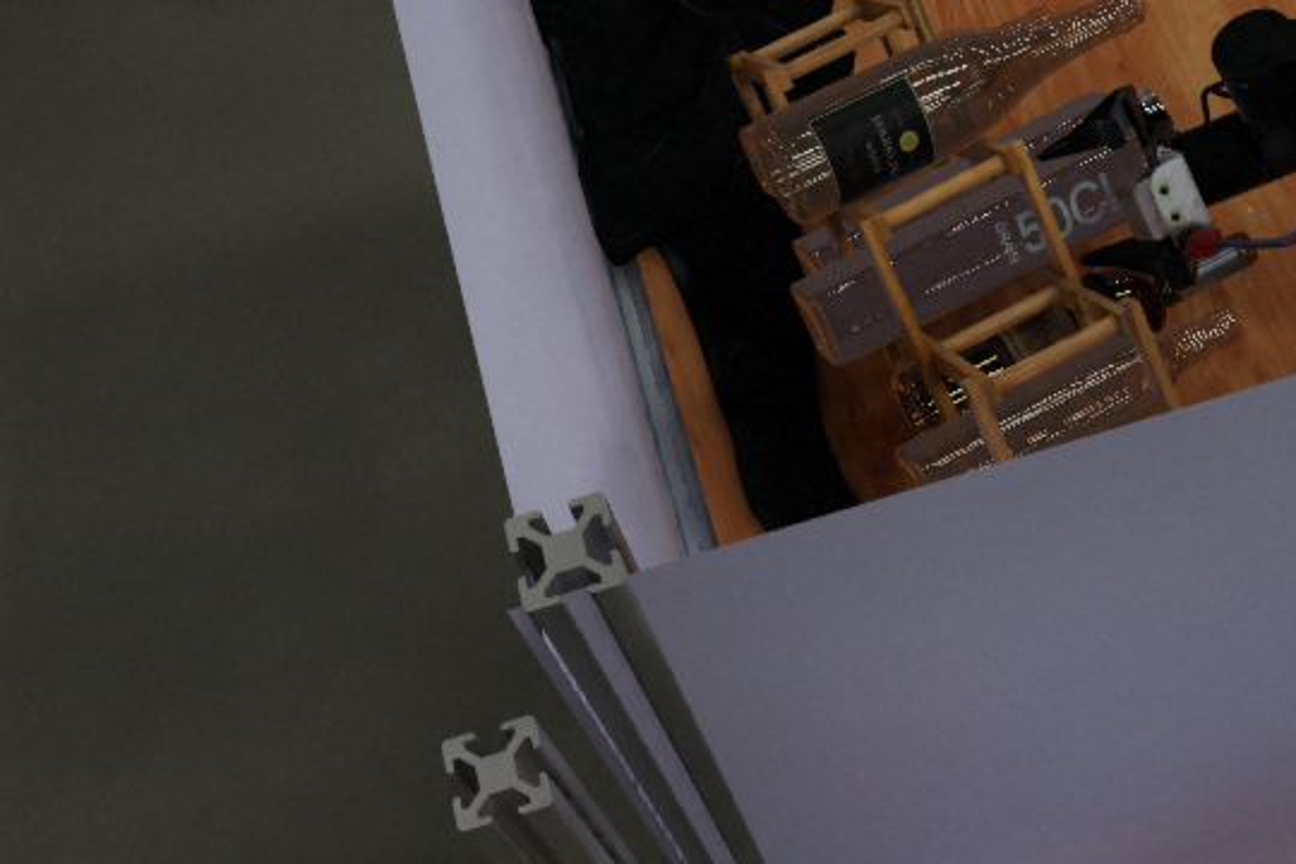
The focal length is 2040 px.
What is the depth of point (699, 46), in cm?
178.4
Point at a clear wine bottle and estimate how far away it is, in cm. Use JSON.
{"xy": [913, 90], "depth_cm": 143.3}
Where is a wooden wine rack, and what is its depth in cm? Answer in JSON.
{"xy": [1093, 315], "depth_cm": 141.3}
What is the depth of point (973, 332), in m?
1.457
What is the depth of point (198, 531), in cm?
251.7
